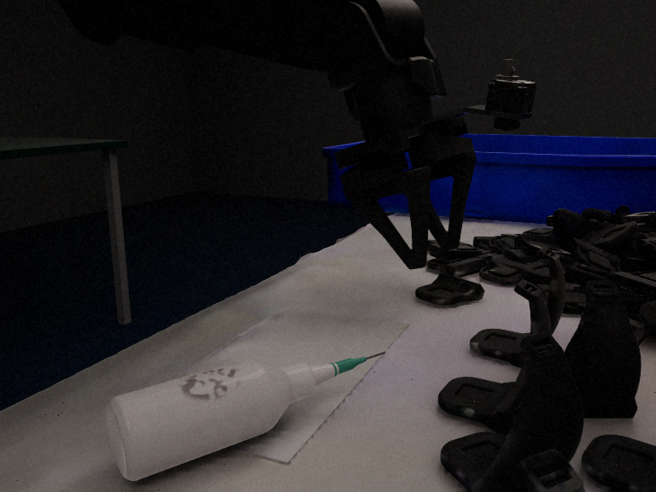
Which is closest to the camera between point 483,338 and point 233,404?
point 233,404
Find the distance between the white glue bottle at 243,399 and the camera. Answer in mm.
257
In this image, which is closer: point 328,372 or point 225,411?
point 225,411
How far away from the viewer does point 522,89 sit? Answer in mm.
389
